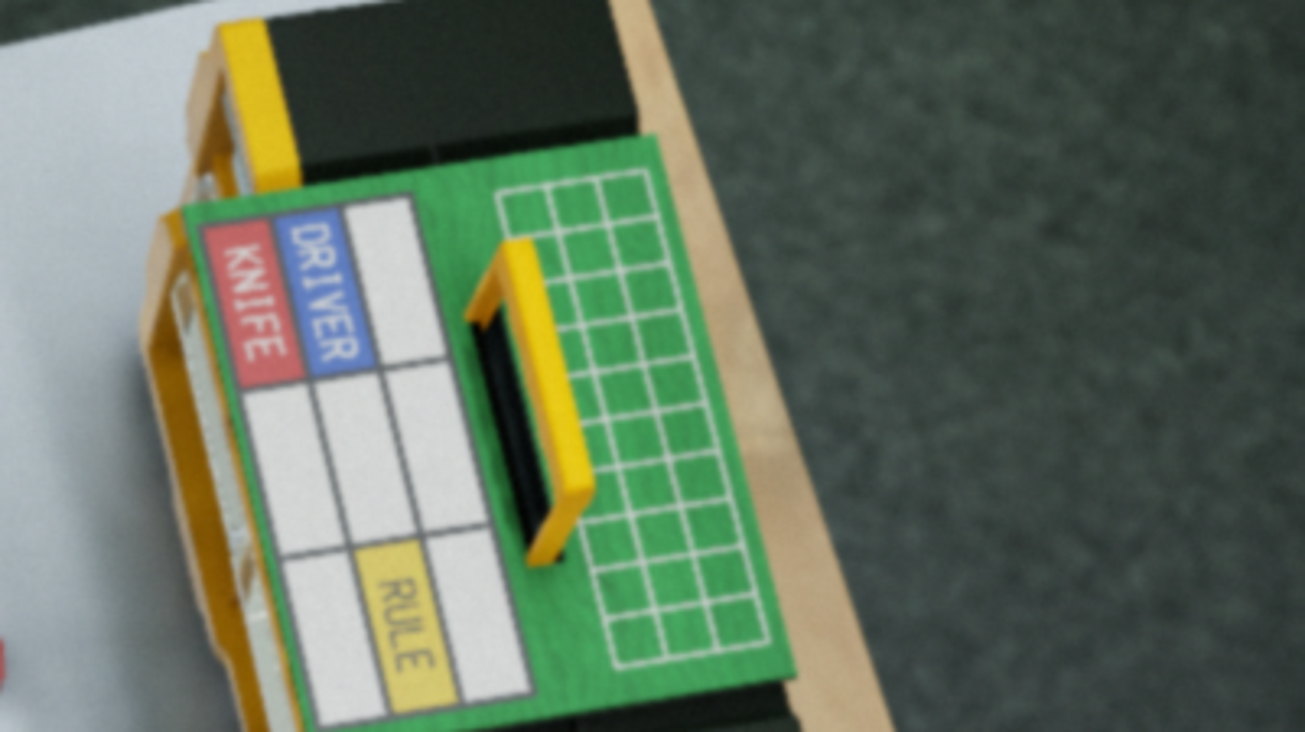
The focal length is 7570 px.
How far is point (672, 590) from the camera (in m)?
2.874
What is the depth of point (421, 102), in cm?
294.8
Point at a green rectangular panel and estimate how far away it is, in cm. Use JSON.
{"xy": [437, 551], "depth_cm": 286.9}
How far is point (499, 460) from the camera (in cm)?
288.7
